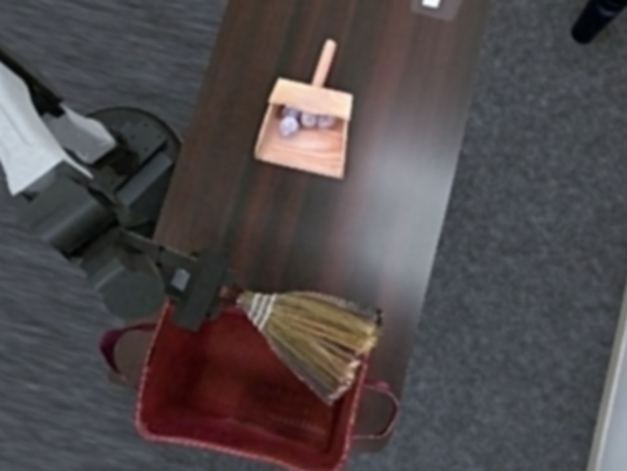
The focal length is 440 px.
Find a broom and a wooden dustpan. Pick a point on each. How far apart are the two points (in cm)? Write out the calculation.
Broom: pixel (304, 330), depth: about 64.2 cm
Wooden dustpan: pixel (299, 150), depth: about 97.6 cm
Difference across the image: about 37.0 cm
Depth difference = 97.6 - 64.2 = 33.4 cm
Distance = sqrt(difference across the image^2 + depth difference^2) = sqrt(37.0^2 + 33.4^2) = 49.8 cm
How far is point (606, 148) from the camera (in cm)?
176.7
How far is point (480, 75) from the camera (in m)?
1.785
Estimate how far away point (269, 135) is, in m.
0.978
